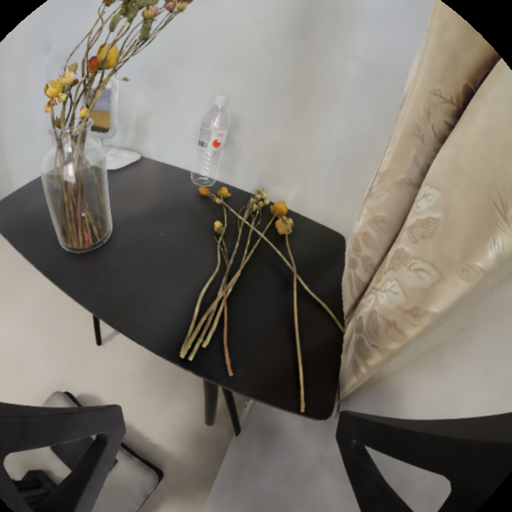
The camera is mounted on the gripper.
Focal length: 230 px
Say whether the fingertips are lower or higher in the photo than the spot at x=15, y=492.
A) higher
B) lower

A)

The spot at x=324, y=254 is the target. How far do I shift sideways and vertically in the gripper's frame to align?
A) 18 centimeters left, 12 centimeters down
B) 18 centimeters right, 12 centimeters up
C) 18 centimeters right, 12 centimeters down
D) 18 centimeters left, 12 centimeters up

B)

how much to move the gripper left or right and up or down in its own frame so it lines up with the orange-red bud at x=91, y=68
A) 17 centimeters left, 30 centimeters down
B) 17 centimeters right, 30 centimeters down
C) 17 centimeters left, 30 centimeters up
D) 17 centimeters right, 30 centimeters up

C)

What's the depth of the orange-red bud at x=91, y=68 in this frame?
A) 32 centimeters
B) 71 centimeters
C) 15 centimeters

C)

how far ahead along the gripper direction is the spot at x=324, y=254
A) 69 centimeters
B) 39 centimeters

B)

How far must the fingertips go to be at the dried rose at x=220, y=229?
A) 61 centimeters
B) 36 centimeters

B)

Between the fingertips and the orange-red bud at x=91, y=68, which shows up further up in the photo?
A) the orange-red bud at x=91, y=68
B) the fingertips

A)

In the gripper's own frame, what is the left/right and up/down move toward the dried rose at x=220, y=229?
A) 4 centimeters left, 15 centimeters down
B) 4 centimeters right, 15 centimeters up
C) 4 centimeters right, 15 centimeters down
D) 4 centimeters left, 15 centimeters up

D)

